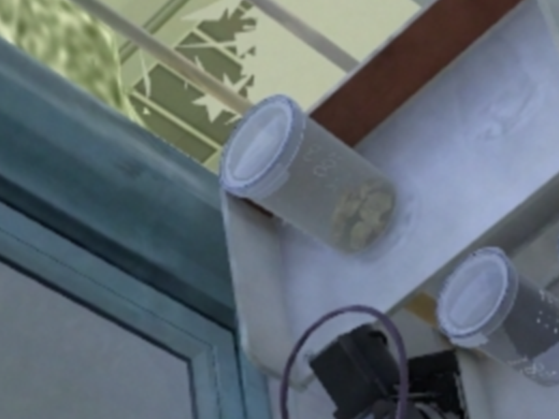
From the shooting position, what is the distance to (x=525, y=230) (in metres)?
1.775

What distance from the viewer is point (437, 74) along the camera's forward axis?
5.040 ft

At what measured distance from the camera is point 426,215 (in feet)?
4.747

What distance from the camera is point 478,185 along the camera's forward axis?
141.1cm

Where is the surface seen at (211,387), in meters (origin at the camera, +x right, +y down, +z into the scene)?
(-0.070, 0.185, 1.686)

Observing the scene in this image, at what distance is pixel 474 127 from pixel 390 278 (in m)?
0.157

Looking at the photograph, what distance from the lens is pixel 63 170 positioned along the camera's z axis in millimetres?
1704

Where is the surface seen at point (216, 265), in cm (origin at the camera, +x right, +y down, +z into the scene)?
(-7.0, 6.2, 181.6)

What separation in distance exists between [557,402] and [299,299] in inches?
12.36

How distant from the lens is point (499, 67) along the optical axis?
147.6cm

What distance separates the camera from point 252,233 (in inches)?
62.43

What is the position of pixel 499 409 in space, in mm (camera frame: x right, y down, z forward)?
(235, 214, 1714)

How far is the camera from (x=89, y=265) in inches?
65.50

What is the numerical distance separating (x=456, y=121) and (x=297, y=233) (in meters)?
0.210

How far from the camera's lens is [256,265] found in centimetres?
155.1
